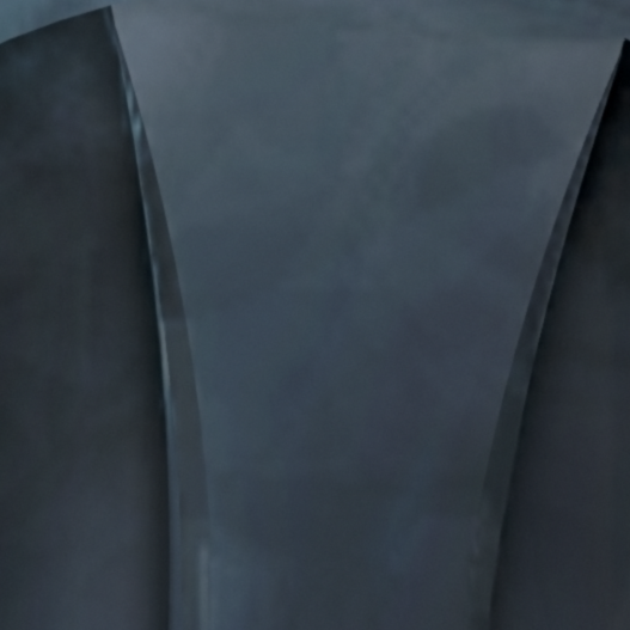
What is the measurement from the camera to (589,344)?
148 millimetres

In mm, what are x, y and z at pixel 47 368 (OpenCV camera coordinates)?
(-28, 6, 147)

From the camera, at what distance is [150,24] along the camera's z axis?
0.126m

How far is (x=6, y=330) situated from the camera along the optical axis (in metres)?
0.145

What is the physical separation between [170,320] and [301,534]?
23 mm

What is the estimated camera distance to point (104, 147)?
0.457 ft

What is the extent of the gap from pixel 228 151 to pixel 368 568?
0.132 ft

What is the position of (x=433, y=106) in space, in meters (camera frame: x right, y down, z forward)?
(0.011, -0.019, 0.126)

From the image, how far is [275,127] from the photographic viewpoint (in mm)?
126

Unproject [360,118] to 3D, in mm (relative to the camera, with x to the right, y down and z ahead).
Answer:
(4, -18, 126)

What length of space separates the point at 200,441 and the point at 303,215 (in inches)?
0.89

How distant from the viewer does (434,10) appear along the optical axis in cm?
12.6

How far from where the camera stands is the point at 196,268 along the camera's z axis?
0.126 m

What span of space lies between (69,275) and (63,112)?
0.018 meters

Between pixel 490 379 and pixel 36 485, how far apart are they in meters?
0.053

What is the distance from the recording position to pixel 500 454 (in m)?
0.129

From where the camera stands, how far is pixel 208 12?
12.6 centimetres
